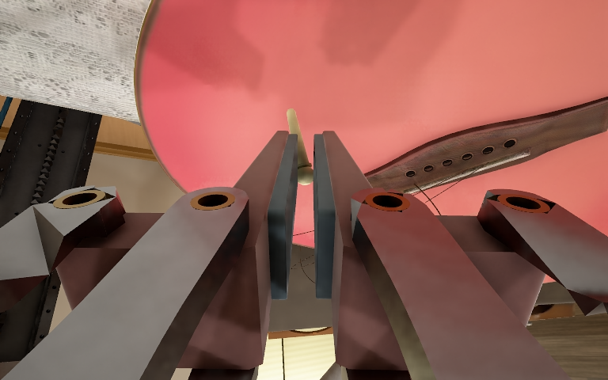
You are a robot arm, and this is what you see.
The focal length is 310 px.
point <451, 122> z distance from camera:
17.5 cm
farther from lens, point <423, 25> or point <374, 343>:
point <423, 25>
3D distance between point <423, 25> and point <378, 293>:
13.6 cm
real distance point <374, 343> to point <325, 108>:
14.0 cm
depth of point <378, 293>:
3.1 cm
